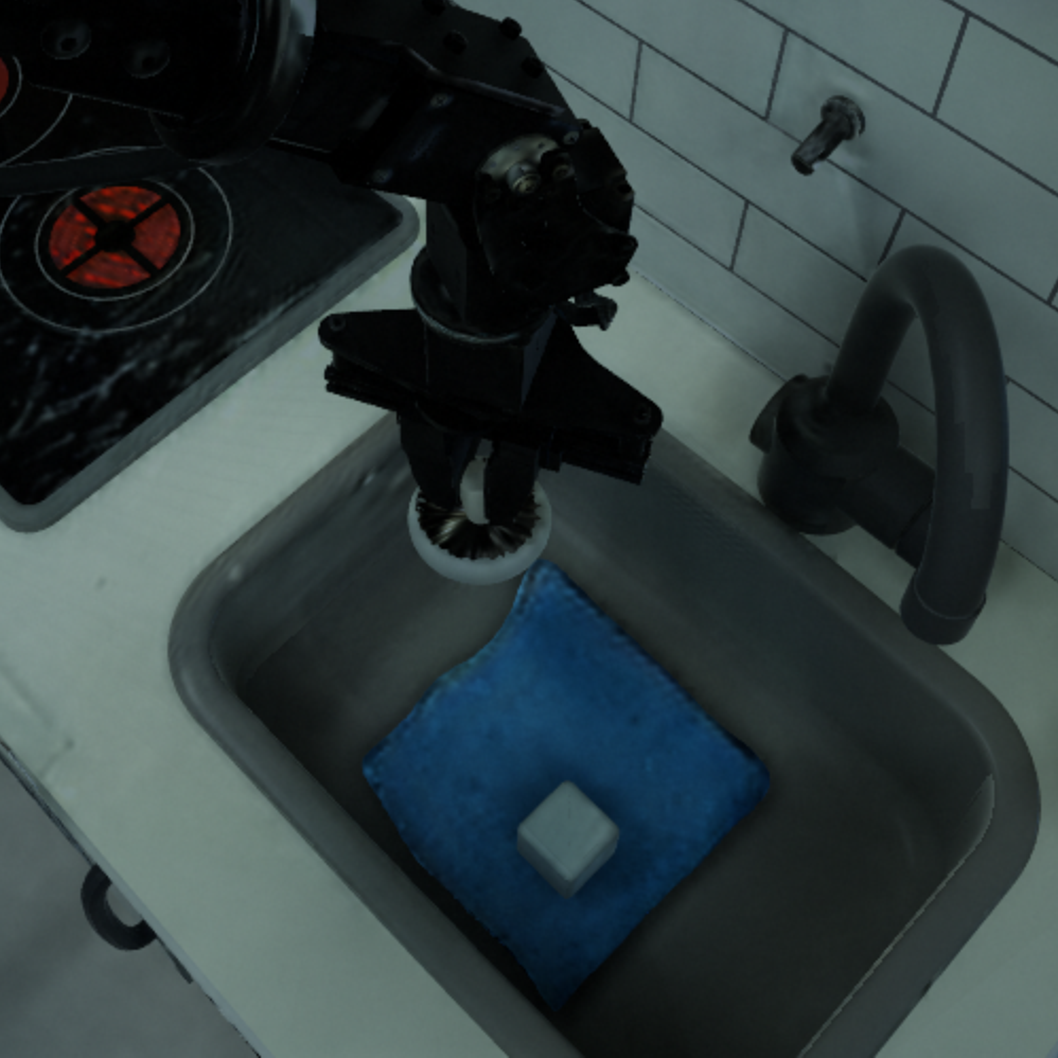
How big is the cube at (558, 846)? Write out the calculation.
Real size ≈ 3.0 cm
Edges: (536, 869), (597, 807)
Size in pixels = √((597 − 536)² + (869 − 807)²) = 87 px
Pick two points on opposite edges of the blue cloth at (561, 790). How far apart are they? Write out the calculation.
Real size ≈ 10.7 cm
Edges: (442, 674), (667, 894)
Size in pixels = √((667 − 442)² + (894 − 674)²) = 315 px
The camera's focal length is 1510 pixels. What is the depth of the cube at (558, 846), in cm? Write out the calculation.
Distance from the camera = focal length × real size / size in pixels = 1510 × 3.0 / 87 = 52.1 cm
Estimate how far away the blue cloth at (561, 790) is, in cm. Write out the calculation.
Distance from the camera = focal length × real size / size in pixels = 1510 × 10.7 / 315 = 51.3 cm
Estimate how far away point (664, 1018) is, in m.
0.49
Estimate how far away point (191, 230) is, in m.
0.58
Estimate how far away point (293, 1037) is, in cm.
42.7
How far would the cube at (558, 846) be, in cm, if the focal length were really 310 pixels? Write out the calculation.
Distance from the camera = focal length × real size / size in pixels = 310 × 3.0 / 87 = 10.7 cm
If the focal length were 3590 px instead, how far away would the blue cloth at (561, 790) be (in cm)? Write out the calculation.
Distance from the camera = focal length × real size / size in pixels = 3590 × 10.7 / 315 = 121.9 cm
